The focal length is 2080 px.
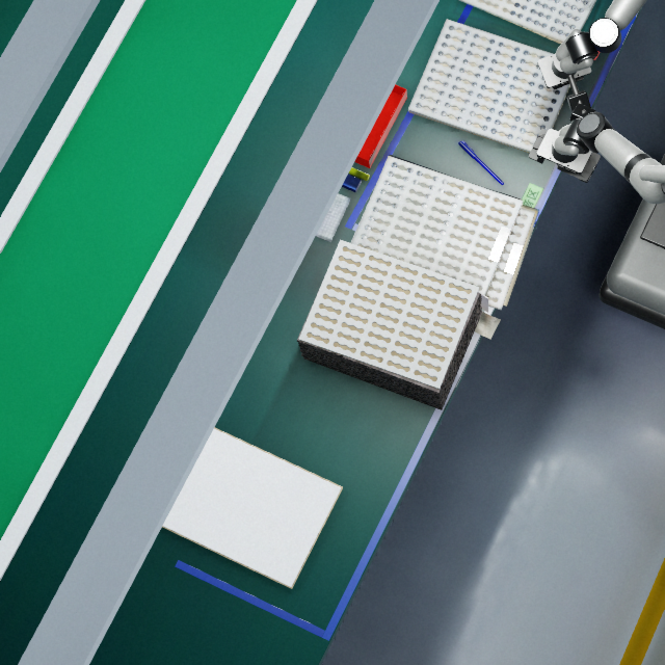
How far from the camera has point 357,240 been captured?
4.497m

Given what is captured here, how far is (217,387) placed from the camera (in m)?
3.206

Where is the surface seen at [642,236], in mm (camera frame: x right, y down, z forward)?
(760, -236, 5110)

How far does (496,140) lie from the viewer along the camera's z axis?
4569 mm

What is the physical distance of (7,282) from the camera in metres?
4.566

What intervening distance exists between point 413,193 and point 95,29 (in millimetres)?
846

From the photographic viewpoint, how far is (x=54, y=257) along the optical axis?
15.017ft

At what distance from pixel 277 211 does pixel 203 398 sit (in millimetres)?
327

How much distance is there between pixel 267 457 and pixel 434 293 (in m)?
0.493

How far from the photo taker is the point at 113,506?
3156 mm

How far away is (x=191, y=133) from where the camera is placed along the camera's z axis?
15.257 ft

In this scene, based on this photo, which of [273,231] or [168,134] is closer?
[273,231]

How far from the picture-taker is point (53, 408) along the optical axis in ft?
14.644

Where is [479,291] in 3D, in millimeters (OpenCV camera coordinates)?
(313, -87, 4440)

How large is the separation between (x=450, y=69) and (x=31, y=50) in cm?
143.0

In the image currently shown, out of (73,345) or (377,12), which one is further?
(73,345)
